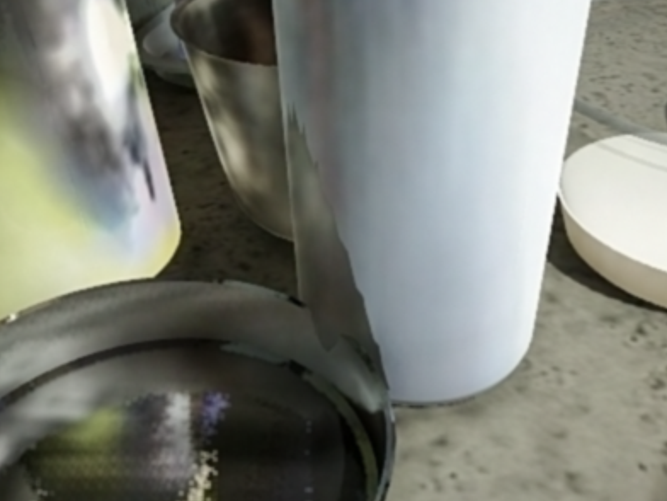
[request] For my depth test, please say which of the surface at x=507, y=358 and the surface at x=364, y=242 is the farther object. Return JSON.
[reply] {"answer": "surface at x=507, y=358"}
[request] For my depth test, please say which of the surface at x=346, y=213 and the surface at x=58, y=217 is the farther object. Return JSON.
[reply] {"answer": "surface at x=58, y=217"}
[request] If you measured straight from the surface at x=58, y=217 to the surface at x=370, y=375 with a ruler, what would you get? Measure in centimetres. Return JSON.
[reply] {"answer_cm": 10.7}
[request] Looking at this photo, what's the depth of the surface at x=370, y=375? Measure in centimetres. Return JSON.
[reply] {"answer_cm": 19.6}
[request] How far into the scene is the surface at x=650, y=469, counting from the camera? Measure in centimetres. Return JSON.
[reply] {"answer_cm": 19.8}
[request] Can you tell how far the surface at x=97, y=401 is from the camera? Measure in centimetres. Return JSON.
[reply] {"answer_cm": 22.2}
